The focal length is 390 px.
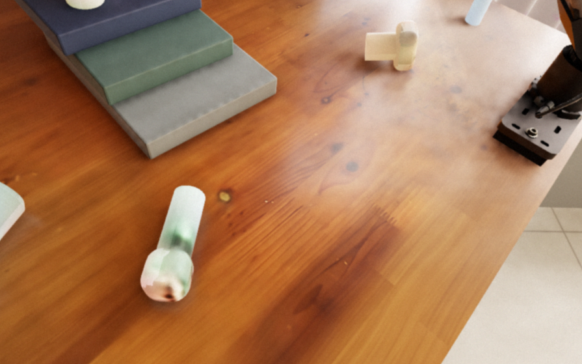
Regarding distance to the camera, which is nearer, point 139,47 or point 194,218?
point 194,218

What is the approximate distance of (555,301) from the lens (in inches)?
45.94

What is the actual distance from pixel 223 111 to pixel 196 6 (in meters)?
0.15

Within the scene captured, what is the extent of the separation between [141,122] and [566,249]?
55.48 inches

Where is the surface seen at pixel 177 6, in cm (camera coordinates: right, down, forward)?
(-13.2, -20.4, 46.1)

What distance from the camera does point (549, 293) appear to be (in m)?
1.18

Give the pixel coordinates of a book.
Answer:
(207,92)

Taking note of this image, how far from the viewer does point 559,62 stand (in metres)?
0.45

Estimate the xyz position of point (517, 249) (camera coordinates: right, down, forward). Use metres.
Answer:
(0.733, 0.219, 1.262)

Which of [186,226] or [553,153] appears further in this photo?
[553,153]

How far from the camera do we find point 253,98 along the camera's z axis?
1.496ft

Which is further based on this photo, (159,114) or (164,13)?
(164,13)

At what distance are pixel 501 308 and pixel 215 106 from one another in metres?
1.09

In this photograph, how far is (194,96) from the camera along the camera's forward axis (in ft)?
1.41

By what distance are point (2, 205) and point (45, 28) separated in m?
0.20

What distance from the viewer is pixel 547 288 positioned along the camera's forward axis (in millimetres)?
1189

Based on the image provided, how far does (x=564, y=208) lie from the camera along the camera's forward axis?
1.38 metres

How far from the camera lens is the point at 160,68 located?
418 mm

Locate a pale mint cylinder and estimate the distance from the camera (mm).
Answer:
(162,286), 294 mm
